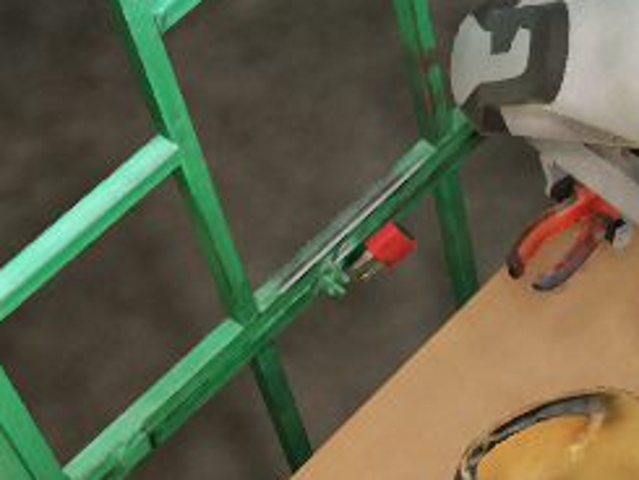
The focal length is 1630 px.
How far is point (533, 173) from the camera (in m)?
2.480
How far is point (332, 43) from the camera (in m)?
2.738
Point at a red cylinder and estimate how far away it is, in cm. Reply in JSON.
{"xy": [387, 246], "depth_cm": 129.8}
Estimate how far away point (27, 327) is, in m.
2.501
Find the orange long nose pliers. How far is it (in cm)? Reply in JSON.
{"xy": [585, 238], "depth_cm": 131.2}
